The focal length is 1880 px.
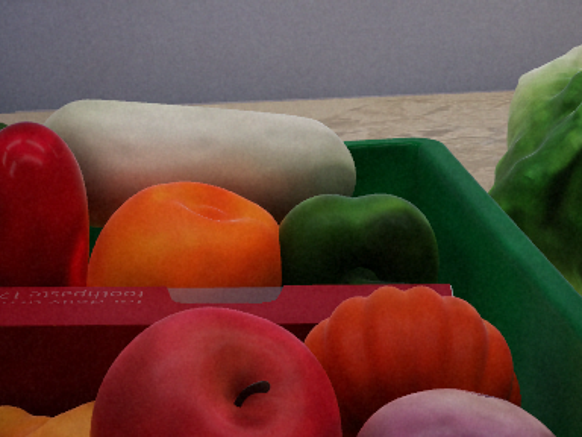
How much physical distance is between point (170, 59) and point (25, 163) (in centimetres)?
46.8

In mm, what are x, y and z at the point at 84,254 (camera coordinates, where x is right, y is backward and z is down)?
(-79, -722, 14)

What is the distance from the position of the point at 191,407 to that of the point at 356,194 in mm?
295

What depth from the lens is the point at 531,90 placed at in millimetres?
865

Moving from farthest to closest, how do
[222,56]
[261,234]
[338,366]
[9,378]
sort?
[222,56] > [261,234] > [9,378] > [338,366]

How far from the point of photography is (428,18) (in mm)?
1183

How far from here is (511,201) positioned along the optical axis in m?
0.800

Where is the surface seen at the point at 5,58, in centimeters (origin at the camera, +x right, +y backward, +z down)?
(-17.6, -115.5, -9.8)

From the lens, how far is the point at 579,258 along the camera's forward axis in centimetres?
80.4

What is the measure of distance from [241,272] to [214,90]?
0.489m

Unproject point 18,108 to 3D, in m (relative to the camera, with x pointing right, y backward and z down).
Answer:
(-0.169, -1.165, -0.068)

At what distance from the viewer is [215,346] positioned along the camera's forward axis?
1.817 ft

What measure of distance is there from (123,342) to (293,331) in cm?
5.9

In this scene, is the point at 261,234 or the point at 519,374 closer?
the point at 519,374

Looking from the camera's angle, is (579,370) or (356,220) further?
(356,220)

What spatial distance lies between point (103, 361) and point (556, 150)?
239 mm

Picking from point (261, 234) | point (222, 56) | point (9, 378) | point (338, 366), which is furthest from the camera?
point (222, 56)

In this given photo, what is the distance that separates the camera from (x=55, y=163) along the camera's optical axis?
0.714 meters

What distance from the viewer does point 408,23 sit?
1182 mm

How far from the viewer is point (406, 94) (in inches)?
47.06

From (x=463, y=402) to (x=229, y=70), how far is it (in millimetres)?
655

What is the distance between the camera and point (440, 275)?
77.7cm

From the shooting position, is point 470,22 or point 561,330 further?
point 470,22
